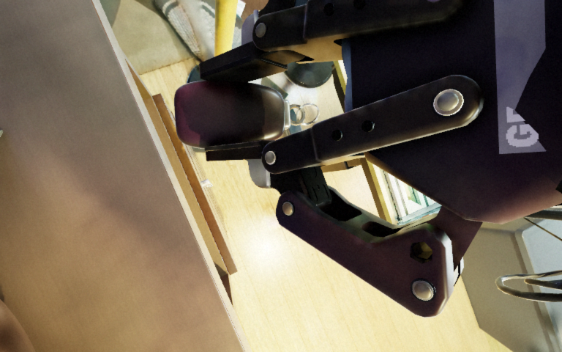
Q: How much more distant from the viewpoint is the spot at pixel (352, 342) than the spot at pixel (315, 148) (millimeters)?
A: 1650
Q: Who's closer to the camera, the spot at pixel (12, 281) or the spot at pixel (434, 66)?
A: spot at pixel (434, 66)
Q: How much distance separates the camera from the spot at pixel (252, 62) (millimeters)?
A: 114
